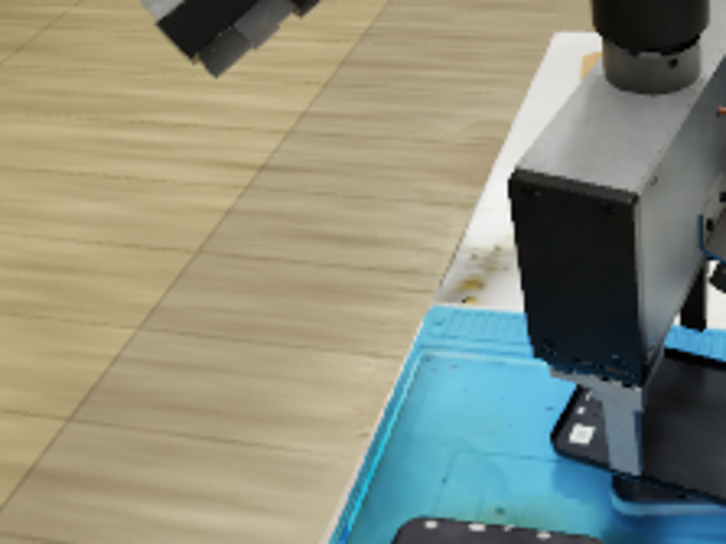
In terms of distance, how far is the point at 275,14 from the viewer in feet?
1.937

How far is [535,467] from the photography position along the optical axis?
48.1 cm

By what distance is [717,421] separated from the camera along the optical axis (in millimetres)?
457

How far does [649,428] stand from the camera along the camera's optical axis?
465 mm

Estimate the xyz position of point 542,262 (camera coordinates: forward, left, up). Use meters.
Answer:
(0.331, -0.060, 0.003)

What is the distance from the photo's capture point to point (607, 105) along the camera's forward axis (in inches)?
13.18

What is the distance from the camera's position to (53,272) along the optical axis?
6.832 ft

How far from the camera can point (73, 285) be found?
204.0 centimetres

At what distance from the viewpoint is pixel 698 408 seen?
46.5 cm

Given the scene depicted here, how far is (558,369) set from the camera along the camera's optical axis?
1.201 ft
